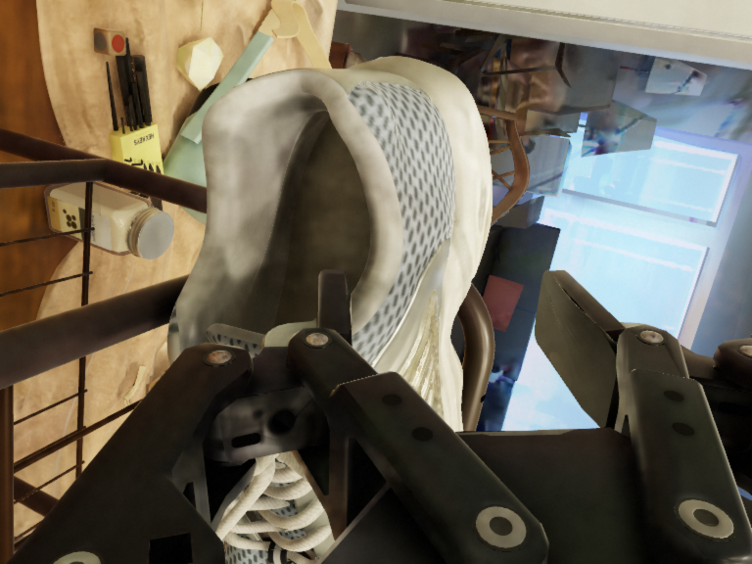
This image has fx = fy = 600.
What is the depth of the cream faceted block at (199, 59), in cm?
61.3
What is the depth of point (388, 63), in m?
0.228
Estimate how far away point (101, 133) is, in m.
0.546
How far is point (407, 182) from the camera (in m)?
0.184
